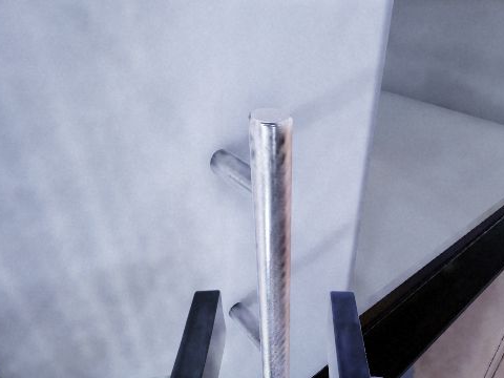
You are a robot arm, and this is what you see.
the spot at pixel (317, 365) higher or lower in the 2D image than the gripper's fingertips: lower
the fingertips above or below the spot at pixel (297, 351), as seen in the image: above
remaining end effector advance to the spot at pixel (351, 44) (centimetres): 7.3
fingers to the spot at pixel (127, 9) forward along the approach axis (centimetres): 2.0
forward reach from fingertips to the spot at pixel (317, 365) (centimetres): 7.1
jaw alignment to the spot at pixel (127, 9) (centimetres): 3.4 to the left; 8.4 up
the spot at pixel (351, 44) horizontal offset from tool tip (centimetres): 2.9 to the right
